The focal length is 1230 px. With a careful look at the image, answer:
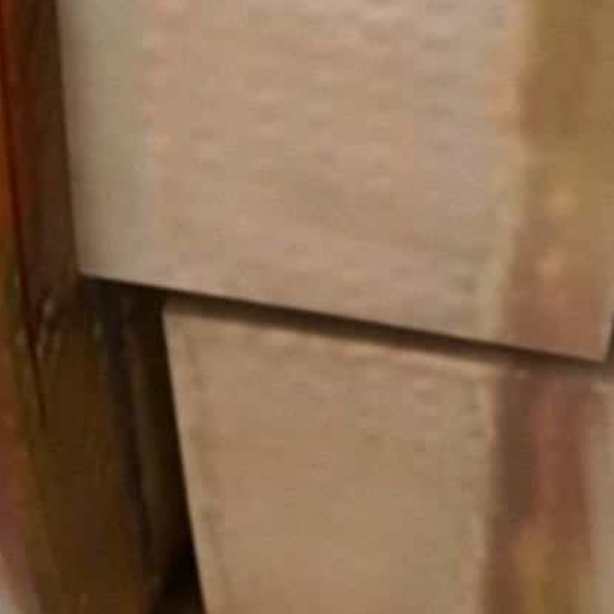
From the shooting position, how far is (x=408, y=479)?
0.155 metres

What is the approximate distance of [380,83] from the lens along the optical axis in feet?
0.422

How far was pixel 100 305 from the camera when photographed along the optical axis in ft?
0.517

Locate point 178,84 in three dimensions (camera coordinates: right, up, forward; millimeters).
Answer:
(-14, 24, 134)

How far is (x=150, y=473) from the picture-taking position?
17.9cm

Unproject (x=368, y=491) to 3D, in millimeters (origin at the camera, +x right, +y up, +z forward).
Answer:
(8, -23, 157)

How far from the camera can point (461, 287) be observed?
0.456 feet

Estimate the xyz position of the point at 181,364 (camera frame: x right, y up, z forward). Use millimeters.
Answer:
(-15, -7, 154)

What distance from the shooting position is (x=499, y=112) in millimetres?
127

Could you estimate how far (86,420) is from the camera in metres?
0.158

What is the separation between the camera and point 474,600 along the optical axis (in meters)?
0.162

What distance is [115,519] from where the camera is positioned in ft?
0.554
